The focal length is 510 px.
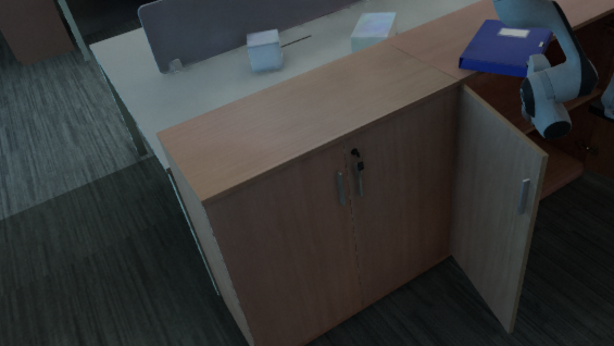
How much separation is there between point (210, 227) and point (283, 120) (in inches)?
16.01

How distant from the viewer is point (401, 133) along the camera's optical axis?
63.45 inches

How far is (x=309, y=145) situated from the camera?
1.46 m

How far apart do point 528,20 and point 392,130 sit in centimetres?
50.3

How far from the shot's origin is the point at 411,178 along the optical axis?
1.76 metres

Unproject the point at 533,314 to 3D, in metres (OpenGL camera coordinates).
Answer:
(0.869, -0.545, -1.924)

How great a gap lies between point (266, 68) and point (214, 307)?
1048 millimetres

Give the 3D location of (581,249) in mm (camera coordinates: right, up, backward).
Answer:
(1168, -326, -2126)

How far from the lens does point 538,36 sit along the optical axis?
1.69 metres

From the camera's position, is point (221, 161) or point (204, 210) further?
point (221, 161)

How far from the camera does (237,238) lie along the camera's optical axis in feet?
4.85

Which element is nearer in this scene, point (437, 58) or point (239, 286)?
point (239, 286)

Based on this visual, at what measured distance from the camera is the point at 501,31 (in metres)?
1.76

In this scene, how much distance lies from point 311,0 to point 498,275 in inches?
60.16

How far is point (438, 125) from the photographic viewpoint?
1.69 metres

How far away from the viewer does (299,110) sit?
161.7cm

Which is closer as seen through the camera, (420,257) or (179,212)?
(420,257)
